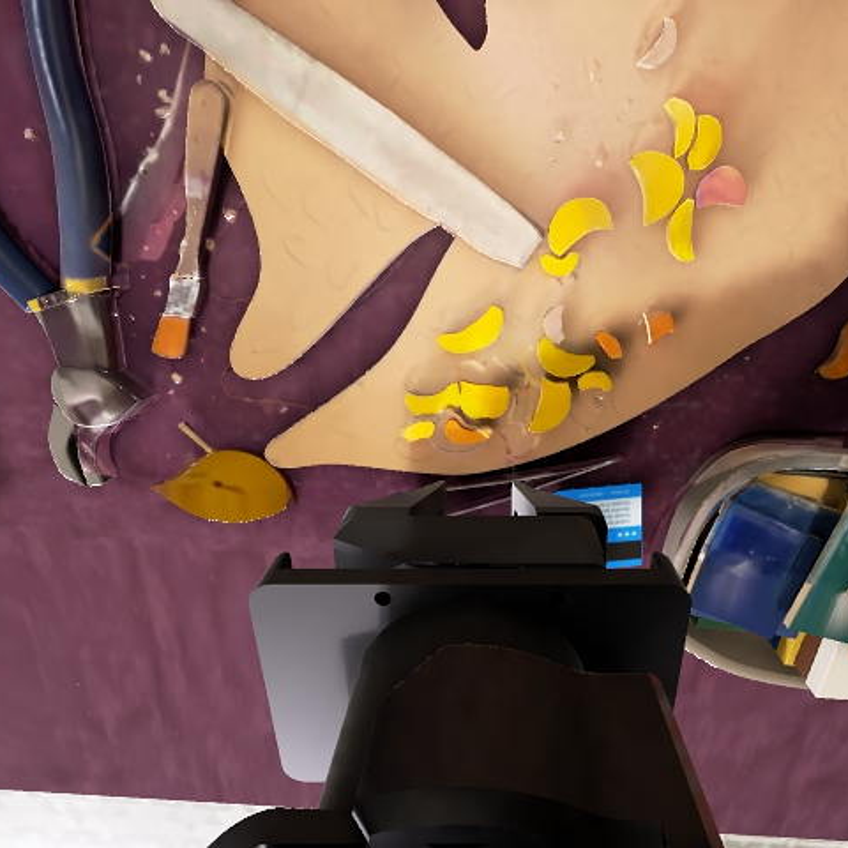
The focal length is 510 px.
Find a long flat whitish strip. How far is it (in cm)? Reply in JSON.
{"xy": [294, 98], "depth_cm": 20.7}
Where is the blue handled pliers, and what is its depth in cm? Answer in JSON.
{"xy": [59, 64], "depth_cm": 20.1}
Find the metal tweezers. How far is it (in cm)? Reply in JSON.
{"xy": [548, 476], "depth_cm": 27.0}
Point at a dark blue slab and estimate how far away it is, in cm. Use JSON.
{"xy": [746, 541], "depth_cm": 24.8}
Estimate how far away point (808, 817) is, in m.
0.382
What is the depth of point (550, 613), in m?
0.118
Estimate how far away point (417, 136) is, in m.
0.212
